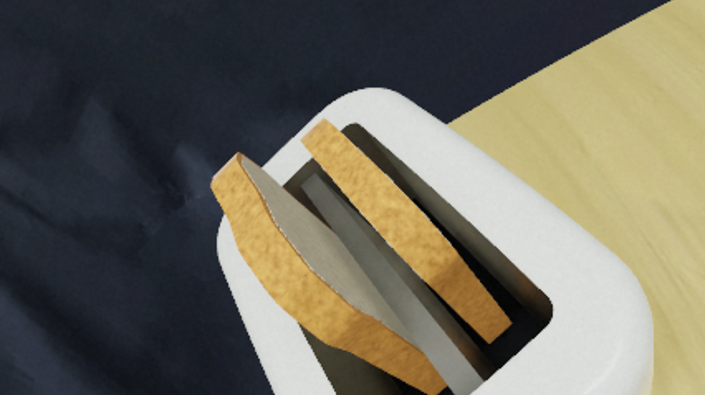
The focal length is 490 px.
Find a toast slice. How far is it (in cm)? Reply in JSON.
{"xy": [411, 233], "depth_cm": 15.0}
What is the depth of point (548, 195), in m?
0.340
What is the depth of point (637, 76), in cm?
34.0
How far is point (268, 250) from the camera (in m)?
0.143
